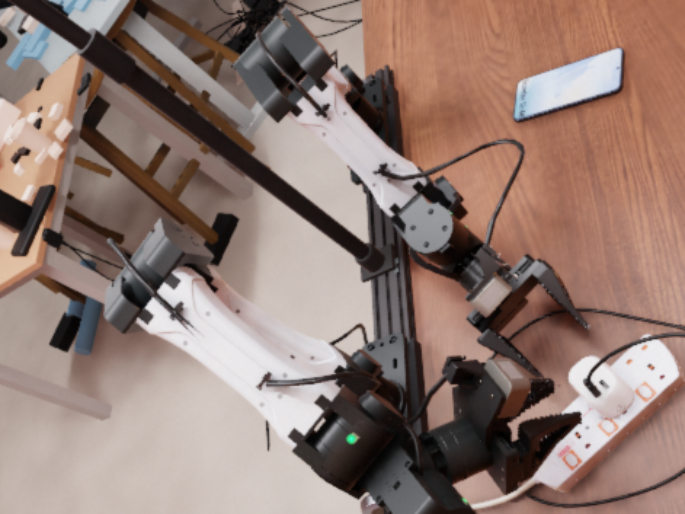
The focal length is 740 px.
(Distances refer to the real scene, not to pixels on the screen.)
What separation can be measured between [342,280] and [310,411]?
5.641 feet

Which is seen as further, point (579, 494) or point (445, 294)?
point (445, 294)

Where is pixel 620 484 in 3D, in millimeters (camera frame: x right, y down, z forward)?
(299, 246, 765)

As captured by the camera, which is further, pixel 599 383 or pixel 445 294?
pixel 445 294

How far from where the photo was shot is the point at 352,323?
2.23 metres

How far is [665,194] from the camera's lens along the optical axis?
90.0 cm

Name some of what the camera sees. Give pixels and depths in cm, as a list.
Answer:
- phone (598,85): 103.4 cm

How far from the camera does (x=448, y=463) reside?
26.36 inches

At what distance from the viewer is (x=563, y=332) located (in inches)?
35.24

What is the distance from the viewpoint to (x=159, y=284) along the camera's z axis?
27.92 inches

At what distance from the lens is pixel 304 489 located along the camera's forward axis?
2044mm

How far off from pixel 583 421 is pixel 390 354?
0.28m

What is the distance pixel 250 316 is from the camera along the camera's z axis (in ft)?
2.50

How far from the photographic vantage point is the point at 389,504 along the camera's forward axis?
61.7cm

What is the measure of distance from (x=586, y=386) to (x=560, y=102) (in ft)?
1.54

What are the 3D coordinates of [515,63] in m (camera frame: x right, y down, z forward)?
(0.266, -0.288, 1.168)

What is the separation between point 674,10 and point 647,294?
418 millimetres
